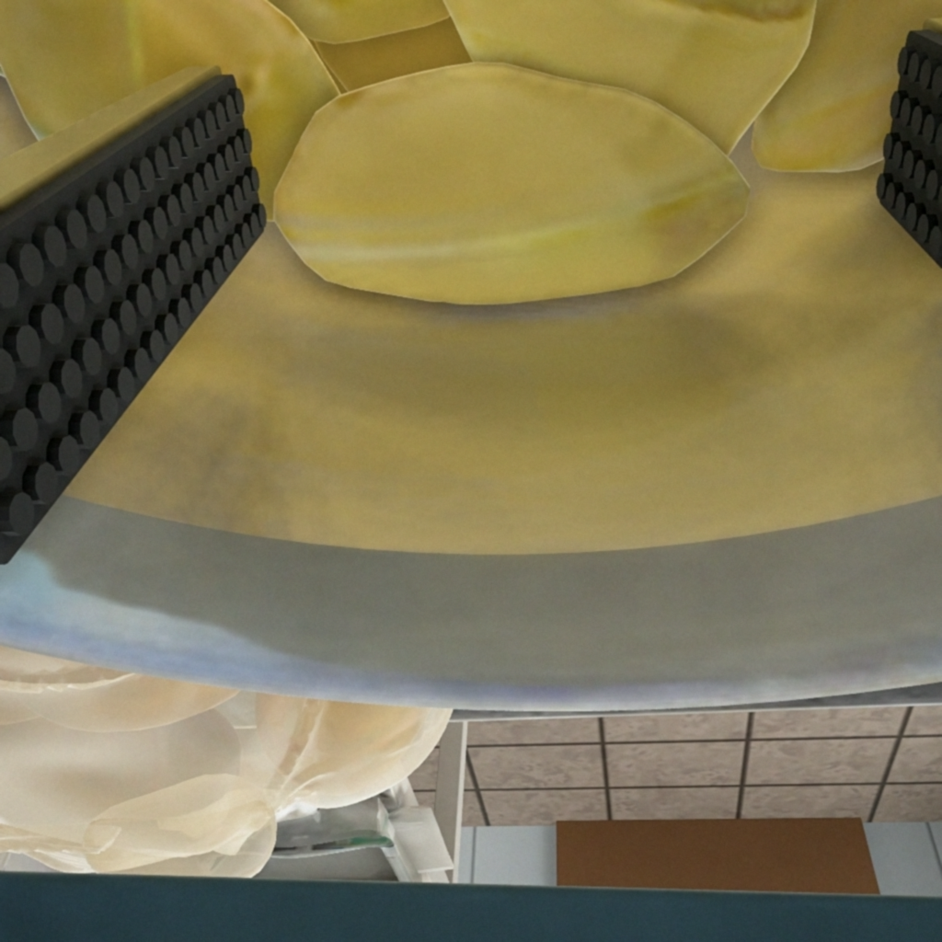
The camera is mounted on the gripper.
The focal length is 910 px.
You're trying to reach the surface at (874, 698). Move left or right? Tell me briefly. Looks like right.
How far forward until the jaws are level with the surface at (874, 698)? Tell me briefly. Roughly 0.112 m.
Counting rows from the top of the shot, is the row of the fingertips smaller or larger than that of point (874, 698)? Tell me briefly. The row number is smaller for the fingertips.
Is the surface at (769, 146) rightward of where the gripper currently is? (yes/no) yes
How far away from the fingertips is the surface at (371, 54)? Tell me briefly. Distance is 0.044 m.
